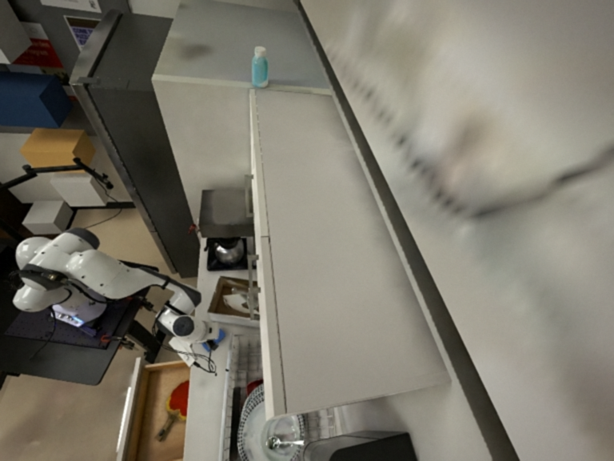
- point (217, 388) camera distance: 119.1cm
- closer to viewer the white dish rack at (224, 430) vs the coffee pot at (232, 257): The white dish rack
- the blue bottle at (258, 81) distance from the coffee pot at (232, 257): 90.6cm
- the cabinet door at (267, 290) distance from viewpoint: 53.1cm
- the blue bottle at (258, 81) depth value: 98.2cm
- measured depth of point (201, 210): 121.6cm
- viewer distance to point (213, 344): 111.4cm
